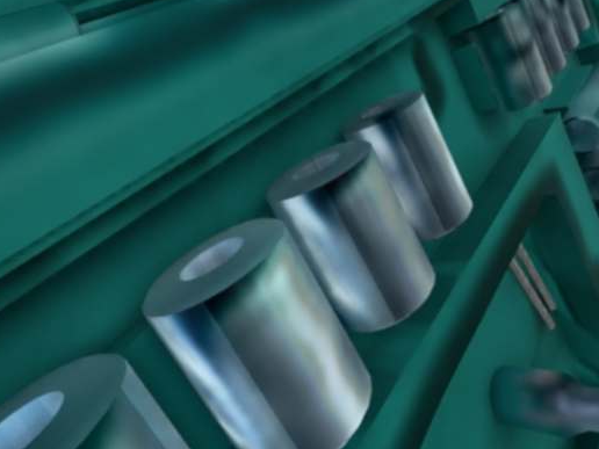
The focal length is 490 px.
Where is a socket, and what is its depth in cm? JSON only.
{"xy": [262, 379], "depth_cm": 4.3}
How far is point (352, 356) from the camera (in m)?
0.050
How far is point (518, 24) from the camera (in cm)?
9.9
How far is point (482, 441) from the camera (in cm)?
9.7
